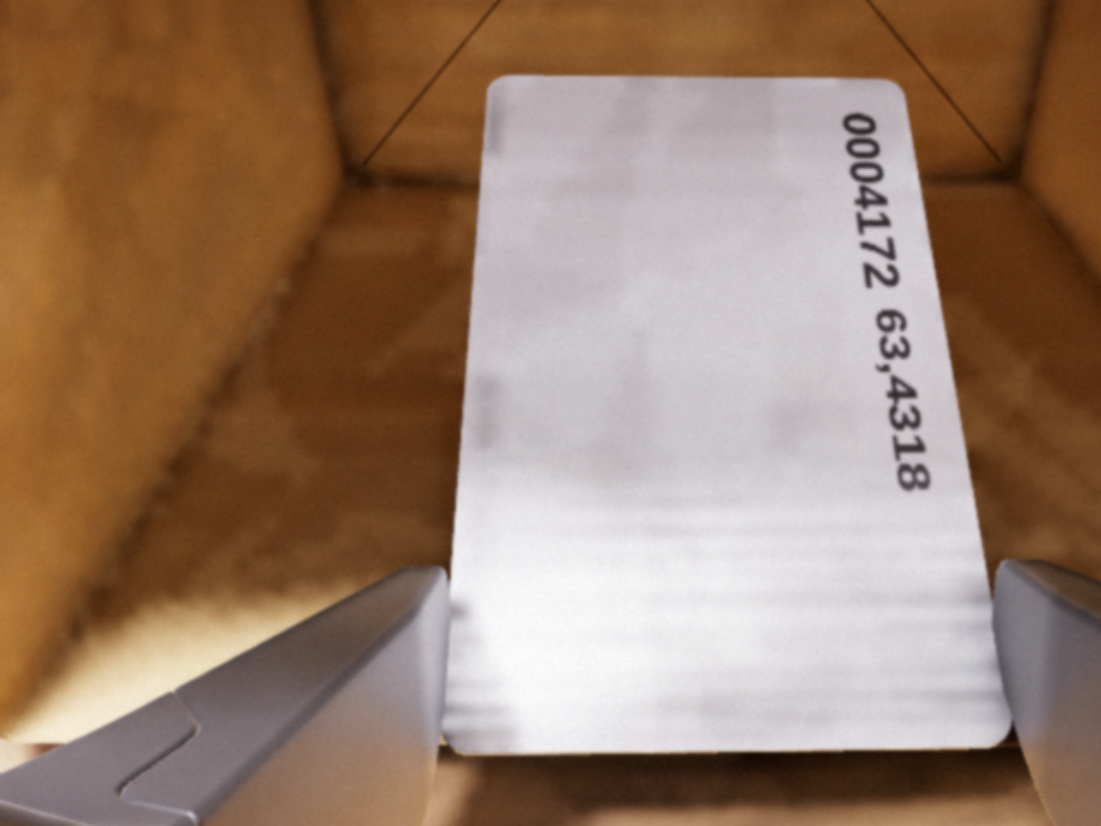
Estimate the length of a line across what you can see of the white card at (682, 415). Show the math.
Actual span ≈ 5.4 cm
Opposite edges: (463, 415), (959, 415)
Apparent span = 959 - 463 = 496 px
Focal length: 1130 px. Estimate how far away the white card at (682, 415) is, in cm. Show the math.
Distance = focal length · actual span / apparent span = 1130 · 5.4 / 496 = 12.3 cm
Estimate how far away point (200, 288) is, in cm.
16.9
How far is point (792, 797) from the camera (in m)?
0.12
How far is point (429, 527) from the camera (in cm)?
15.1
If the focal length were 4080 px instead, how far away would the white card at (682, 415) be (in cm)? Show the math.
Distance = focal length · actual span / apparent span = 4080 · 5.4 / 496 = 44.4 cm
